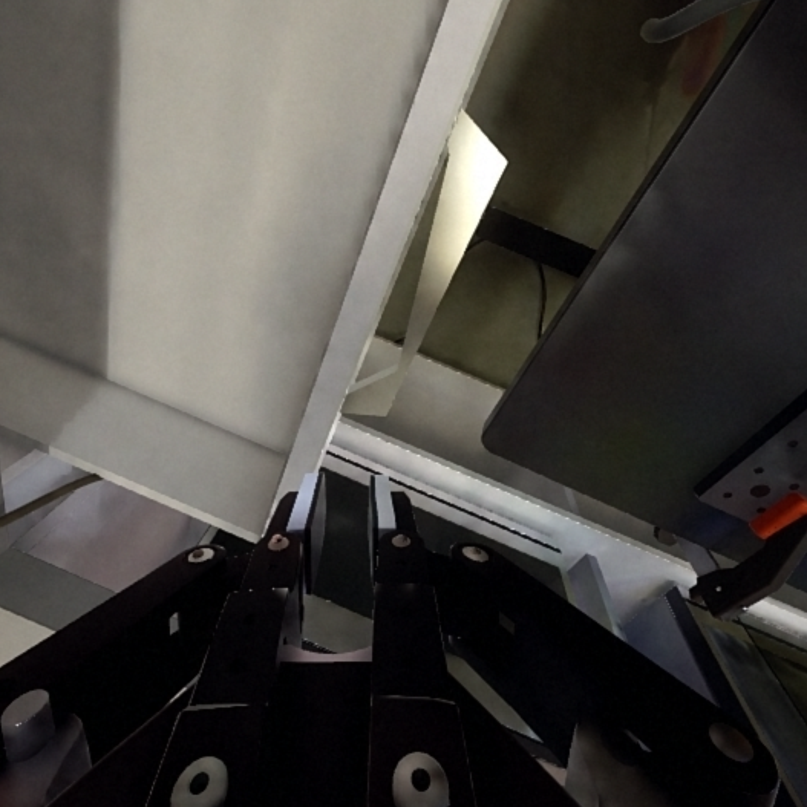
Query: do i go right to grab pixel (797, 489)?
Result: Yes.
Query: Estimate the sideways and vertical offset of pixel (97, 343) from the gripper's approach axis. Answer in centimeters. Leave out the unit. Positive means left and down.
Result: 28.6, -1.6
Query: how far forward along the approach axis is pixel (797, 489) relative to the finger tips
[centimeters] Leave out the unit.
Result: 10.5
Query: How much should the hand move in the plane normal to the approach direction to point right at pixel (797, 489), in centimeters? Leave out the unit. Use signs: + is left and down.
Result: -29.1, 5.4
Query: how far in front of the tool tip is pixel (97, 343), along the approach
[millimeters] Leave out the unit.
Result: 296
